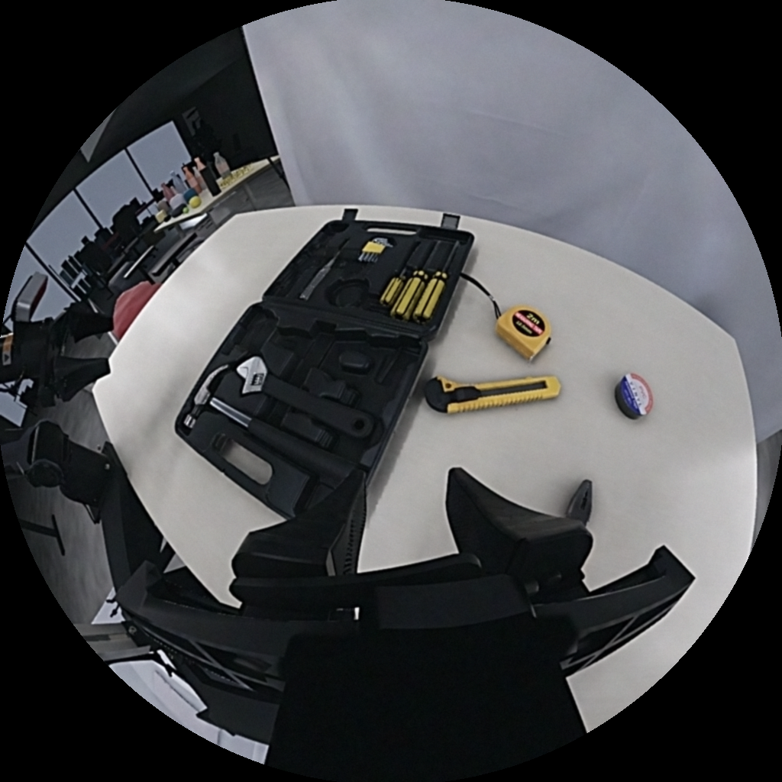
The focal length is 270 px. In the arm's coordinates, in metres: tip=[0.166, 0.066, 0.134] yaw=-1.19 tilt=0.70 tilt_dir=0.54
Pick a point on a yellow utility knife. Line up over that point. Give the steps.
Yellow utility knife: at (453, 397)
Spot straight below the gripper: (418, 501)
Gap right in the picture ≈ 0.038 m
Gap up in the picture ≈ 0.098 m
Picture right, in the arm's axes = (cos(yaw), sin(yaw)) = (cos(-1.19), sin(-1.19)) = (0.372, -0.928)
Picture up, in the arm's axes = (-sin(yaw), cos(yaw)) = (0.928, 0.372)
Move = gap right × picture right + gap up × picture up = 0.038 × (0.372, -0.928) + 0.098 × (0.928, 0.372) = (0.105, 0.001) m
Target = tip + move = (0.166, 0.066) + (0.105, 0.001) = (0.271, 0.067) m
Length of the move = √(0.105² + 0.001²) = 0.105 m
Already lined up (within 0.02 m)? 0.105 ≥ 0.02, so no
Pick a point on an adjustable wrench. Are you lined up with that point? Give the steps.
Adjustable wrench: at (256, 377)
Spot straight below the gripper: (418, 501)
Gap right in the picture ≈ -0.175 m
Gap up in the picture ≈ 0.127 m
Picture right, in the arm's axes = (cos(yaw), sin(yaw)) = (cos(-1.19), sin(-1.19)) = (0.372, -0.928)
Picture up, in the arm's axes = (-sin(yaw), cos(yaw)) = (0.928, 0.372)
Move = gap right × picture right + gap up × picture up = -0.175 × (0.372, -0.928) + 0.127 × (0.928, 0.372) = (0.053, 0.210) m
Target = tip + move = (0.166, 0.066) + (0.053, 0.210) = (0.219, 0.276) m
Length of the move = √(0.053² + 0.210²) = 0.217 m
Lined up (within 0.02 m)? 0.217 ≥ 0.02, so no
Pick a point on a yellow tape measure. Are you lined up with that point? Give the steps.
Yellow tape measure: at (528, 330)
Spot straight below the gripper: (418, 501)
Gap right in the picture ≈ 0.132 m
Gap up in the picture ≈ 0.166 m
Picture right, in the arm's axes = (cos(yaw), sin(yaw)) = (cos(-1.19), sin(-1.19)) = (0.372, -0.928)
Picture up, in the arm's axes = (-sin(yaw), cos(yaw)) = (0.928, 0.372)
Move = gap right × picture right + gap up × picture up = 0.132 × (0.372, -0.928) + 0.166 × (0.928, 0.372) = (0.203, -0.061) m
Target = tip + move = (0.166, 0.066) + (0.203, -0.061) = (0.369, 0.005) m
Length of the move = √(0.203² + (-0.061)²) = 0.212 m
Lined up (within 0.02 m)? 0.212 ≥ 0.02, so no
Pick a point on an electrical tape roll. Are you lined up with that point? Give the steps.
Electrical tape roll: at (638, 403)
Spot straight below the gripper: (418, 501)
Gap right in the picture ≈ 0.256 m
Gap up in the picture ≈ 0.068 m
Picture right, in the arm's axes = (cos(yaw), sin(yaw)) = (cos(-1.19), sin(-1.19)) = (0.372, -0.928)
Picture up, in the arm's axes = (-sin(yaw), cos(yaw)) = (0.928, 0.372)
Move = gap right × picture right + gap up × picture up = 0.256 × (0.372, -0.928) + 0.068 × (0.928, 0.372) = (0.158, -0.212) m
Target = tip + move = (0.166, 0.066) + (0.158, -0.212) = (0.324, -0.146) m
Length of the move = √(0.158² + (-0.212)²) = 0.264 m
Lined up (within 0.02 m)? 0.264 ≥ 0.02, so no
